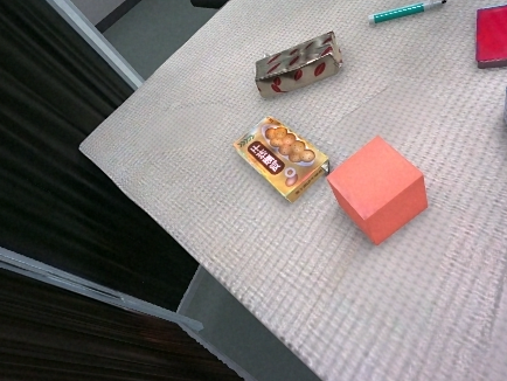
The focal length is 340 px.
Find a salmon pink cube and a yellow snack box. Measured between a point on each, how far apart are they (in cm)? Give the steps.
Salmon pink cube: pixel (396, 194), depth: about 32.4 cm
Yellow snack box: pixel (284, 146), depth: about 48.0 cm
Offset in the image plane: about 12.6 cm
Depth offset = 48.0 - 32.4 = 15.6 cm
Total distance = sqrt(offset in the image plane^2 + depth offset^2) = sqrt(12.6^2 + 15.6^2) = 20.1 cm
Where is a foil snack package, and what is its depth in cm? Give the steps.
Position in the image: (272, 80)
Edges: (255, 81), (339, 51)
Apparent size = sqrt((339 - 255)^2 + (81 - 51)^2) = 89 px
True size: about 15.1 cm
Depth = focal length * true size / apparent size = 340 * 15.1 / 89 = 57.7 cm
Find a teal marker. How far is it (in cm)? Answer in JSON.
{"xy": [403, 11], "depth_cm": 57.8}
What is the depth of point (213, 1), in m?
1.50
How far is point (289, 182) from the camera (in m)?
0.44
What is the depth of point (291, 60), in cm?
56.7
